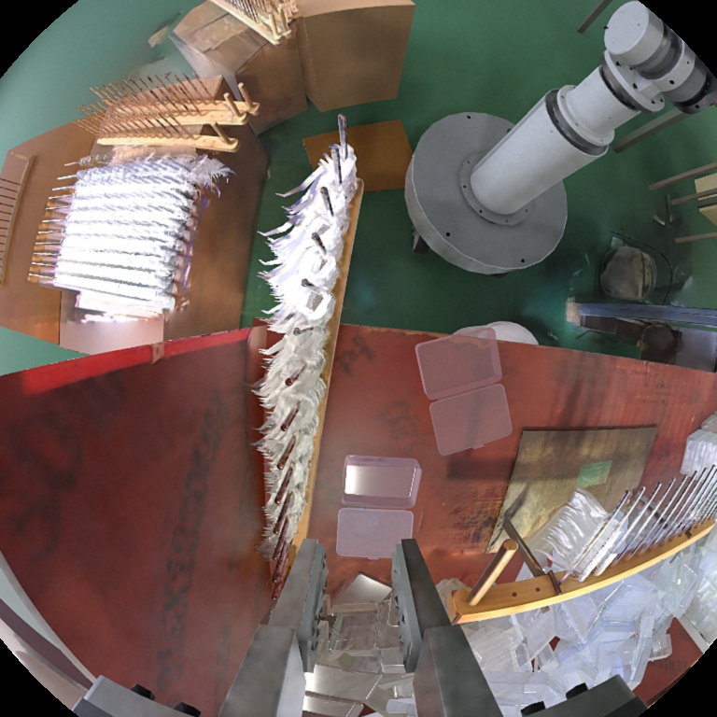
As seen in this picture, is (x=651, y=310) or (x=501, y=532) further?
(x=651, y=310)

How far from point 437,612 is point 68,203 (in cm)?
103.3

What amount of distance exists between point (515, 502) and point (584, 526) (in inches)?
4.99

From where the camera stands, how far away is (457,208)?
0.796m

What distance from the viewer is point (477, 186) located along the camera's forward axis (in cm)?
74.2

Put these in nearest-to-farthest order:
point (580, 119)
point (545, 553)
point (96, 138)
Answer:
1. point (545, 553)
2. point (580, 119)
3. point (96, 138)

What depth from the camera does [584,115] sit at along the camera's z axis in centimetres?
31.6

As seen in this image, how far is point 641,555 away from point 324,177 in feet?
1.773

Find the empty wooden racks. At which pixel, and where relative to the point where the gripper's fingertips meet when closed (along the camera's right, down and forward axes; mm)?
(153, 137), offset (-513, -615, 443)

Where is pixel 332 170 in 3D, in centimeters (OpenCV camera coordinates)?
(-2.1, -15.1, 22.0)

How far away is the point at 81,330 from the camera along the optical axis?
61.1cm

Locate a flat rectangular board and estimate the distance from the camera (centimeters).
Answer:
[541,482], 35.0 centimeters

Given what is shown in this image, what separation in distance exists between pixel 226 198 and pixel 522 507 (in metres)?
1.033

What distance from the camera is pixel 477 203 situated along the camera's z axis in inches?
30.86

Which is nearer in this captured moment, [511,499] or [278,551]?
[278,551]

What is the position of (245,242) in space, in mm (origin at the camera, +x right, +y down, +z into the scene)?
(-422, -432, 1059)

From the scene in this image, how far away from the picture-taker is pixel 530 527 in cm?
36.1

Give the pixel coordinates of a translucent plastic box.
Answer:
(457, 375)

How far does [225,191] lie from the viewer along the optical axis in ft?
2.580

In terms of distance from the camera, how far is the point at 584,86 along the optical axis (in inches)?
10.81
